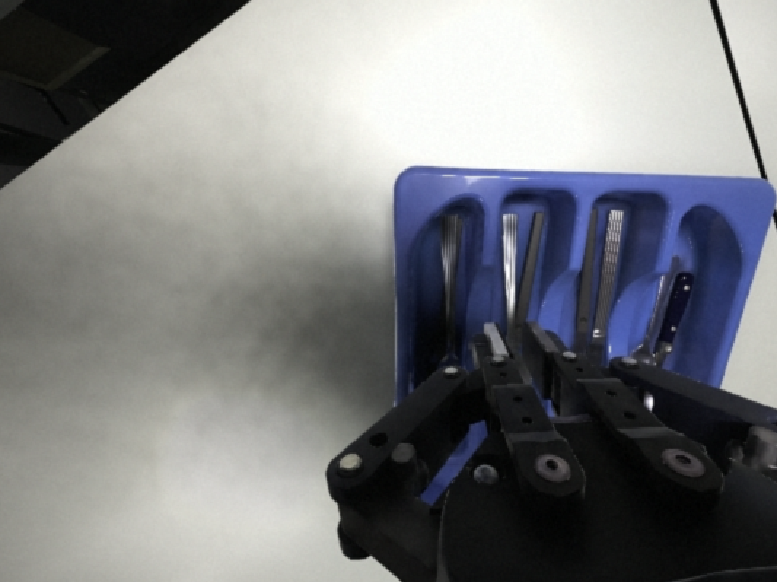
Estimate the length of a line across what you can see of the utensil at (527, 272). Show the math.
Physical size ≈ 12.7 cm
Endpoints: (514, 349), (538, 211)
Size in the image = √((538 - 514)² + (349 - 211)²) = 140 px
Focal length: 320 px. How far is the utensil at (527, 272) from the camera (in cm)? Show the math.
Depth = focal length · physical size / size in the image = 320 · 12.7 / 140 = 29.0 cm
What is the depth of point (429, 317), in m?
0.308
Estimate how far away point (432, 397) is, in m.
0.103
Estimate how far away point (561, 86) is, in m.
0.258
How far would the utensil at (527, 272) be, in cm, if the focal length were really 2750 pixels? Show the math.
Depth = focal length · physical size / size in the image = 2750 · 12.7 / 140 = 249.5 cm
